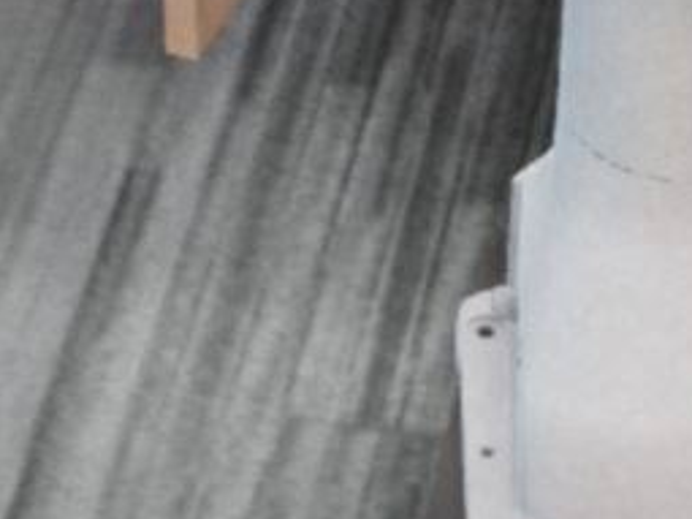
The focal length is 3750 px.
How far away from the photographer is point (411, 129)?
1785mm

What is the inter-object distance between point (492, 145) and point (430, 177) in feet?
0.127

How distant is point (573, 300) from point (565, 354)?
23 mm

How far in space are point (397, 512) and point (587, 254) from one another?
14.2 centimetres

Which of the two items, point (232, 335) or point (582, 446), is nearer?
point (582, 446)

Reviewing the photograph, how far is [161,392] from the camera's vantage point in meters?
1.643

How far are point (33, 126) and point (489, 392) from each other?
0.296 meters

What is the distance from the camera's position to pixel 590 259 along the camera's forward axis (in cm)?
154.0

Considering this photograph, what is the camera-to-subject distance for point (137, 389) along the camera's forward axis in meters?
1.644

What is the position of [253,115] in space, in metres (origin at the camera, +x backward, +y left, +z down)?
(-1.792, 0.044, -0.069)

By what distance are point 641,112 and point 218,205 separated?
0.300m

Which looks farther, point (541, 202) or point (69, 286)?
point (69, 286)

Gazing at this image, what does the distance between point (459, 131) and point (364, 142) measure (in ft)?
0.151

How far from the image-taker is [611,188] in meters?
1.532

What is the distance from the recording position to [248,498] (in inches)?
62.73

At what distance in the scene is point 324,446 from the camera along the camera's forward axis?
5.308ft

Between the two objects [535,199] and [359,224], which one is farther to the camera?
[359,224]

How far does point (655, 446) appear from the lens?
1.518 m

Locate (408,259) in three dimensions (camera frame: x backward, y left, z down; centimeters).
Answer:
(-171.3, -2.8, 0.0)

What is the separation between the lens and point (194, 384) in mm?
1647

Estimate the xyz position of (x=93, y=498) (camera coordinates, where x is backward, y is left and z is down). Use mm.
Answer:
(-1592, 107, 102)
